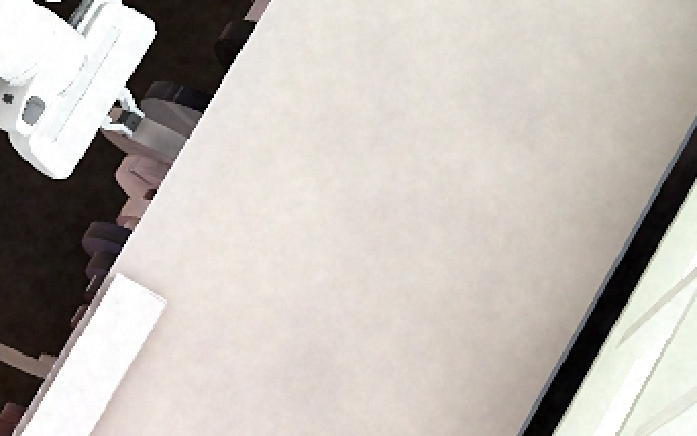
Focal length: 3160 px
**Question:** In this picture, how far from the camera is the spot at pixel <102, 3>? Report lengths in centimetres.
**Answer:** 340cm.

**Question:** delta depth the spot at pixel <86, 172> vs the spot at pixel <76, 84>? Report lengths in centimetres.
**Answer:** The spot at pixel <86, 172> is 151cm farther back.

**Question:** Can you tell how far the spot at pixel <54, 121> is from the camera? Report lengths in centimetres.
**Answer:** Its depth is about 338cm.

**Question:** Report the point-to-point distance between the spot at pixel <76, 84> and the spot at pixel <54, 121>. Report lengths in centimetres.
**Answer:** My estimate is 5cm.

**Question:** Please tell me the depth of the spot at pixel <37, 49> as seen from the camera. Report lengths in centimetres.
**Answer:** That's 332cm.

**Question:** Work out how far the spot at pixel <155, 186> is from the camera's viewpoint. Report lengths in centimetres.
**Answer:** About 351cm from the camera.

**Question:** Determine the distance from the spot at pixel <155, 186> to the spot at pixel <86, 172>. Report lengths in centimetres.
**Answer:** Close to 138cm.

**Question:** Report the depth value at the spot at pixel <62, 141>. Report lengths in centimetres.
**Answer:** 338cm.

